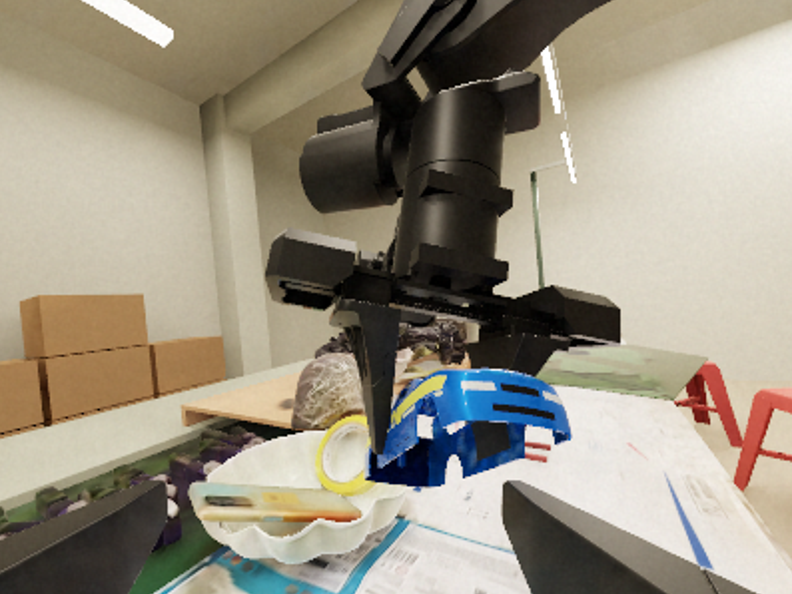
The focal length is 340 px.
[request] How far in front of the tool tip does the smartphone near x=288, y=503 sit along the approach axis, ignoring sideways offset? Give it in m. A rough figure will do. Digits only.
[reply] 0.23
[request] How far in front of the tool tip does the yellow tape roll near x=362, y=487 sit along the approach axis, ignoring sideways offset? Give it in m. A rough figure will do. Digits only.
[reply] 0.31
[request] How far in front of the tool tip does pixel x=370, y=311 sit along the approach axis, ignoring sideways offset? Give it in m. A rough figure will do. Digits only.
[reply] 0.08
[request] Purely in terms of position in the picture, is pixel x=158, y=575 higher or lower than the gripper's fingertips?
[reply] lower
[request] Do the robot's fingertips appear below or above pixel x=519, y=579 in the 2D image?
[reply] above
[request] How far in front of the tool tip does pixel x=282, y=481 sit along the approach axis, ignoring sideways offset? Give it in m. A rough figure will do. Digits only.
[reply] 0.35
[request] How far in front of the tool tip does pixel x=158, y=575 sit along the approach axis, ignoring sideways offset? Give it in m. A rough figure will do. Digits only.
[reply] 0.24
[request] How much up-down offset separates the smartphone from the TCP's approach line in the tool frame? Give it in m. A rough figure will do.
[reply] 0.15 down
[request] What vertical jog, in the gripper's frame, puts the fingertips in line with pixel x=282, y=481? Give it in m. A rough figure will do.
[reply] 0.20 down
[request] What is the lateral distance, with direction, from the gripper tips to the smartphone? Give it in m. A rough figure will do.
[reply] 0.06 left
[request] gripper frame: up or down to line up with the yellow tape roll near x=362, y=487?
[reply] down
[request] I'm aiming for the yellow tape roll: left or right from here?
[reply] right
